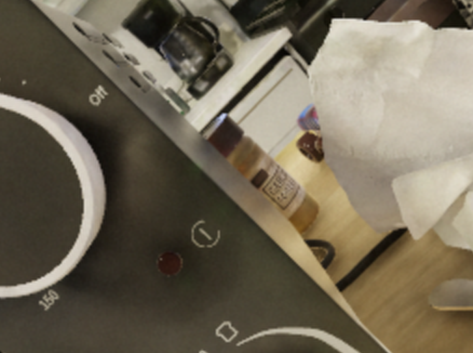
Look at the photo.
the coffee pot width (real)	0.18 m
